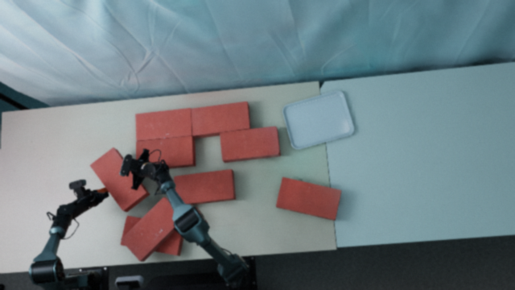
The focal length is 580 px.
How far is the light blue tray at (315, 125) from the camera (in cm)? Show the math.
Physical size ≈ 26.2 cm
Edge pixels: (287, 128), (349, 111)
Size in pixels = √((349 − 287)² + (128 − 111)²) = 64 px
Depth = focal length × physical size ÷ size in pixels = 580 × 26.2 ÷ 64 = 237.4 cm
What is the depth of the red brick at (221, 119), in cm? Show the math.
Physical size ≈ 24.5 cm
Edge pixels: (191, 123), (250, 116)
Size in pixels = √((250 − 191)² + (123 − 116)²) = 59 px
Depth = focal length × physical size ÷ size in pixels = 580 × 24.5 ÷ 59 = 240.8 cm
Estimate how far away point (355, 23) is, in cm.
198.6
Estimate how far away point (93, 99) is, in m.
2.655
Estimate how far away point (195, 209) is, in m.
1.984
